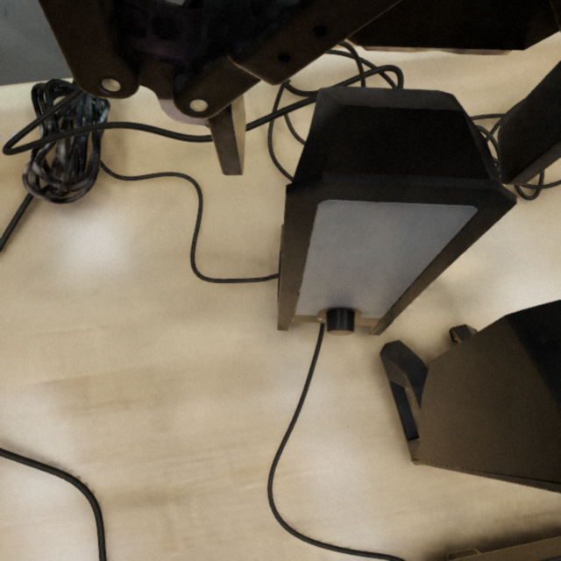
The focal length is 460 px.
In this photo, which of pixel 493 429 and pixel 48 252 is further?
pixel 48 252

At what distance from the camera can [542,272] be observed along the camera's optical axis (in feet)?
0.95

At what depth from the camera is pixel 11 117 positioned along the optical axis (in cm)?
30.8

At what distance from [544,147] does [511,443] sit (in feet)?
0.29

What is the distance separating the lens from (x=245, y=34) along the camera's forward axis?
0.273ft

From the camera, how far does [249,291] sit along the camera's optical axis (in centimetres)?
28.5

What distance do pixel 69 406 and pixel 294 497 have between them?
0.14 meters

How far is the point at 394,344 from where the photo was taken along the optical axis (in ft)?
0.89

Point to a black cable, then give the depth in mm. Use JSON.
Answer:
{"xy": [47, 469], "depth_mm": 256}

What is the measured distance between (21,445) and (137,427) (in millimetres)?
67

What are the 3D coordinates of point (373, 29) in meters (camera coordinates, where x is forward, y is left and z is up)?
(0.085, -0.017, 0.047)

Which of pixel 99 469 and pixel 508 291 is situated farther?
pixel 508 291

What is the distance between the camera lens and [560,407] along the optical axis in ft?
0.39

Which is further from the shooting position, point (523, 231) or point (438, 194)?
point (523, 231)

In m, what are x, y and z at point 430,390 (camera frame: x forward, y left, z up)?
(0.217, -0.072, -0.052)

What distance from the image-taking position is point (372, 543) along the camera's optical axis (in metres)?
0.26

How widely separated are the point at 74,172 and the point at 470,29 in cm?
27.1

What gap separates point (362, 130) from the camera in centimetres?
12.6
